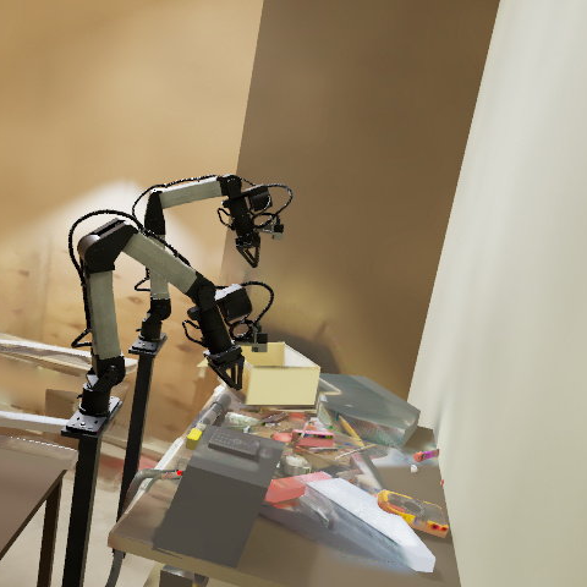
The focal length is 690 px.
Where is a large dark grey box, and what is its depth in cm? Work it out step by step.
Pixel: (207, 482)
Edges: (179, 483), (260, 509)
Size in pixels = √((260 - 179)² + (509 - 483)²) = 85 px
True size ≈ 13.7 cm
Depth = focal length × true size / size in pixels = 690 × 13.7 / 85 = 111.2 cm
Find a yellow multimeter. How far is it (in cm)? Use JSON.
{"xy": [427, 521], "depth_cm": 128.3}
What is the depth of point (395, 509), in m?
1.29
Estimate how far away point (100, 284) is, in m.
1.44
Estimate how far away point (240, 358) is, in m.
1.56
